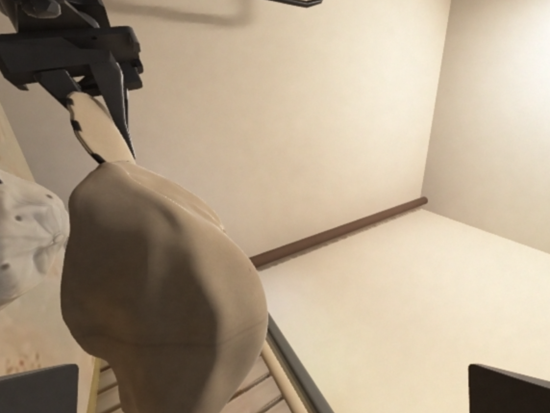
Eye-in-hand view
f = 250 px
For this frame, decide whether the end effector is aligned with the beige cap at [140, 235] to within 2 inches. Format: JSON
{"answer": false}
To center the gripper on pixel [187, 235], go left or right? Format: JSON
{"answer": "left"}
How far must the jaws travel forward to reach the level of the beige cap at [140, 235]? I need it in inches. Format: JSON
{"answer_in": 2.4}
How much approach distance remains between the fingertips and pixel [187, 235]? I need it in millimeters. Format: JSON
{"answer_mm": 70}
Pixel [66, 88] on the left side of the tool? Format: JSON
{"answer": true}
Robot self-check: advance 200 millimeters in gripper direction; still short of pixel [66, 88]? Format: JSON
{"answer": false}
